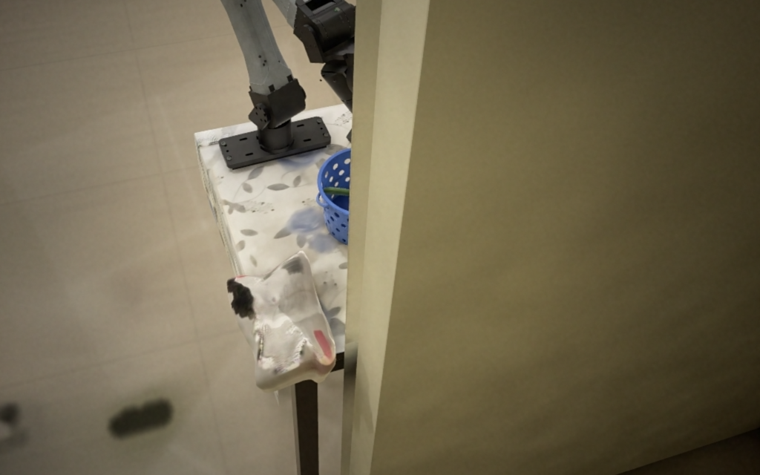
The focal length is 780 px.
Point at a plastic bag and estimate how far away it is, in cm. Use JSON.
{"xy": [273, 325], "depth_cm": 114.0}
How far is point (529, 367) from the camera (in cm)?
118.3
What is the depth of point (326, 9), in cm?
109.3
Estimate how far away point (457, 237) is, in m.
0.835
